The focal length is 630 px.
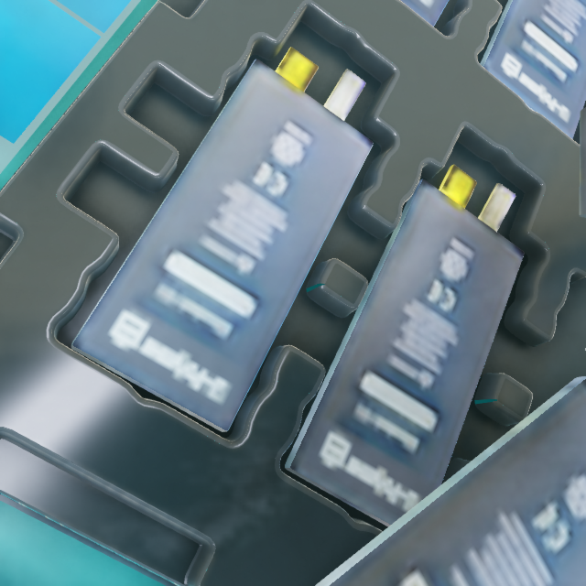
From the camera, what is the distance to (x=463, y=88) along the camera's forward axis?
206 millimetres

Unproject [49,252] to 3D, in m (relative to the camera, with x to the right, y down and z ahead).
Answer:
(-0.056, -0.009, 0.145)

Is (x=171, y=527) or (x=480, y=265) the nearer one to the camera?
(x=171, y=527)

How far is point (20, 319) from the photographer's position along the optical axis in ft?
0.457

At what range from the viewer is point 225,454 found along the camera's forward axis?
15.0 cm

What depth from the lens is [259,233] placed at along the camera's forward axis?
0.557ft

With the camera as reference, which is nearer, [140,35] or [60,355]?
[60,355]

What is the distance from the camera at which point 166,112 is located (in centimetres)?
17.2

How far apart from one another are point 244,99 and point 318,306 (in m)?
0.062

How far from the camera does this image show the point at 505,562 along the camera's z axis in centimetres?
13.3

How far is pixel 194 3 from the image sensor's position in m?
0.181

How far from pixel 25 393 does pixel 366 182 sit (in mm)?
111

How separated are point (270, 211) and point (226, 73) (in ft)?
0.131

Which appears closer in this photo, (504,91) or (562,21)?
(504,91)

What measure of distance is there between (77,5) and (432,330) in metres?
0.139

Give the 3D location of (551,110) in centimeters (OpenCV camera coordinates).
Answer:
(9.2, -6.5, 22.4)

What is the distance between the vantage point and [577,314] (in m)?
0.212
